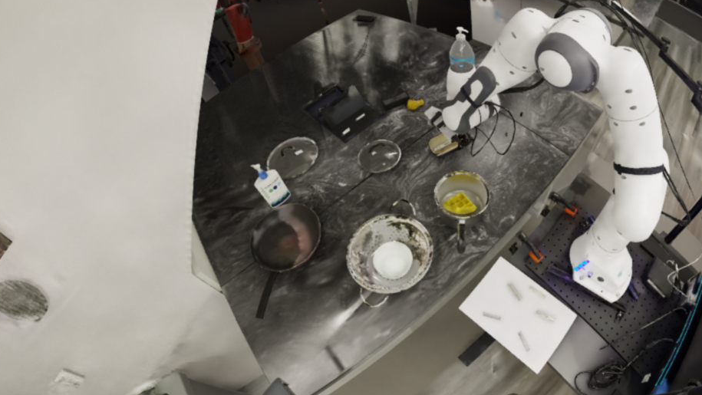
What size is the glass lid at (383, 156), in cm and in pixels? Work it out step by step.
Actual size: about 16.8 cm
Endpoints: (357, 156), (400, 156)
Apparent size = 400 - 357 = 43 px
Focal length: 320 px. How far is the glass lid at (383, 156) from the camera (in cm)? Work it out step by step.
Depth = focal length * actual size / apparent size = 320 * 16.8 / 43 = 125.0 cm
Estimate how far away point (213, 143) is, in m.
1.658
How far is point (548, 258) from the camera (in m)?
0.765
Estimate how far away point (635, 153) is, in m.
0.367
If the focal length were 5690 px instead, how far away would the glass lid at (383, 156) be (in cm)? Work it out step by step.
Depth = focal length * actual size / apparent size = 5690 * 16.8 / 43 = 2223.1 cm
